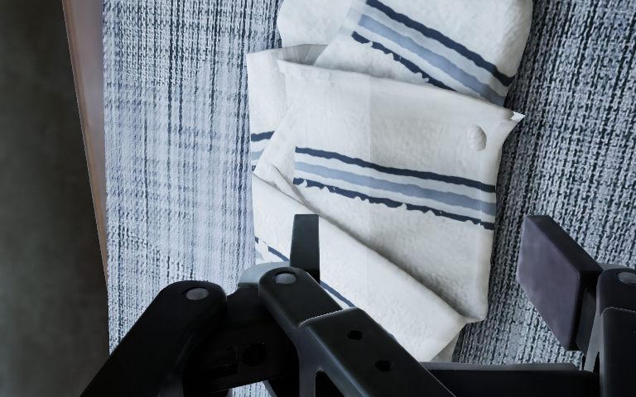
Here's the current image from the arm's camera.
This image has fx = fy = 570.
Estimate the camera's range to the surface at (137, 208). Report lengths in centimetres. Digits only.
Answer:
28.4
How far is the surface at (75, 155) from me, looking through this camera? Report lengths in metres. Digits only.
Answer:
0.394
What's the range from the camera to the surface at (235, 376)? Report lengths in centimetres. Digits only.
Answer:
11.8
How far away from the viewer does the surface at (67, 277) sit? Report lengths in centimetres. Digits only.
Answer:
39.3
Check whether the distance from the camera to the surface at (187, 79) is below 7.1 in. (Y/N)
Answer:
N
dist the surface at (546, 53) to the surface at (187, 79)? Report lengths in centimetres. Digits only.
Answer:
15.1
